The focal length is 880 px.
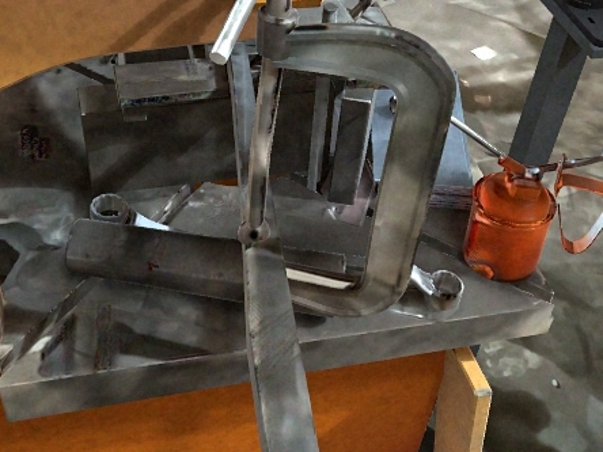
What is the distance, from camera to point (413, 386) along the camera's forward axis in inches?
36.50

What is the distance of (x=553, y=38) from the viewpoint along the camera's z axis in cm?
118.2

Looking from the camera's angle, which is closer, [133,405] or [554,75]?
[133,405]

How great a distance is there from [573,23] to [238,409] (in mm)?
639

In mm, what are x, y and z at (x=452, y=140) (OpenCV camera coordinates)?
(154, -87, 899)

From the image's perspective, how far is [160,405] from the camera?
32.81 inches

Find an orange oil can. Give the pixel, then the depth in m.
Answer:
(492, 231), 0.773 m

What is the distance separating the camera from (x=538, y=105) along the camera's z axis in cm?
124.2

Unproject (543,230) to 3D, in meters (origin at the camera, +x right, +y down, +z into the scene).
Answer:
(0.211, 0.003, 0.774)

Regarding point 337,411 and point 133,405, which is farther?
point 337,411

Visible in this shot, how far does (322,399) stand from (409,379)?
0.093 metres

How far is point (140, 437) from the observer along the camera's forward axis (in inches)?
34.01

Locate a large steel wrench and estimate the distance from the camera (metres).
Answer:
(452, 285), 0.785 metres

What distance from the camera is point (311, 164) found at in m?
0.868

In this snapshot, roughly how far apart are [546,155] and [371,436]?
0.549 m

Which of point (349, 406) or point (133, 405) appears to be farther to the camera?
point (349, 406)

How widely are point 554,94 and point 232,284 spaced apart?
2.224 ft

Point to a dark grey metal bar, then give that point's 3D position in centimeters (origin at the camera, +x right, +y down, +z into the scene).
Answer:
[158,259], at (-12.0, 2.8, 73.2)

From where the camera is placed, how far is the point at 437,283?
2.591ft

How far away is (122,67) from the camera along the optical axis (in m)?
0.772
